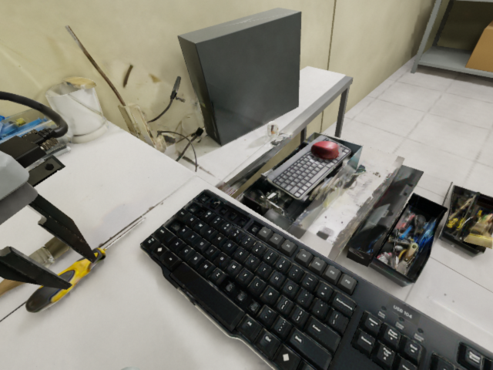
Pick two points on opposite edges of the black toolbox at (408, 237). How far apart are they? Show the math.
Physical size ≈ 20.0 cm
Edge pixels: (392, 228), (431, 251)
Size in pixels = sqrt((431 - 392)^2 + (251 - 228)^2) = 45 px
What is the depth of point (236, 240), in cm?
33.1
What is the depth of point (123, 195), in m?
0.43
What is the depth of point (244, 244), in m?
0.32
